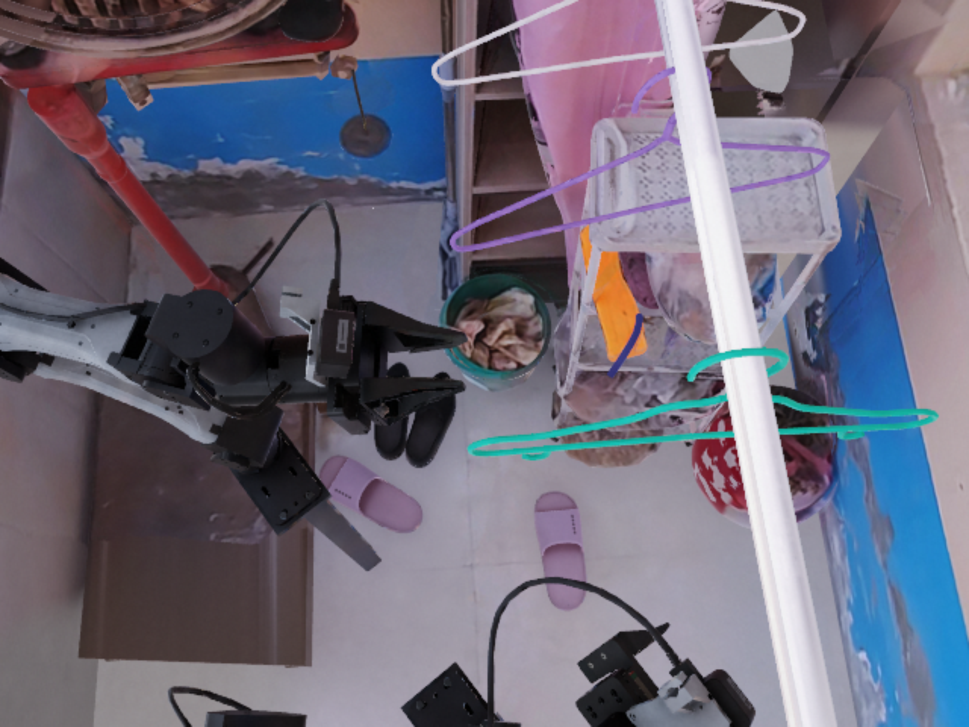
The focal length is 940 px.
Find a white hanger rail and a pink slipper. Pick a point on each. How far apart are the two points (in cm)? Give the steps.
White hanger rail: at (783, 585), depth ≈ 57.8 cm
Pink slipper: at (405, 517), depth ≈ 216.8 cm
Gap across the image ≈ 42.8 cm
Depth gap = 216.8 - 57.8 = 159.0 cm
Total distance = sqrt(gap across the image^2 + depth gap^2) = sqrt(42.8^2 + 159.0^2) = 164.7 cm
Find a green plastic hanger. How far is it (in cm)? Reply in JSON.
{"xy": [542, 450], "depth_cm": 83.8}
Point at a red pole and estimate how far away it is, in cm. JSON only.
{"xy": [71, 115], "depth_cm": 142.2}
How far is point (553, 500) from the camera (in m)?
2.173
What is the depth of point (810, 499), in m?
2.018
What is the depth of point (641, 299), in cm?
151.4
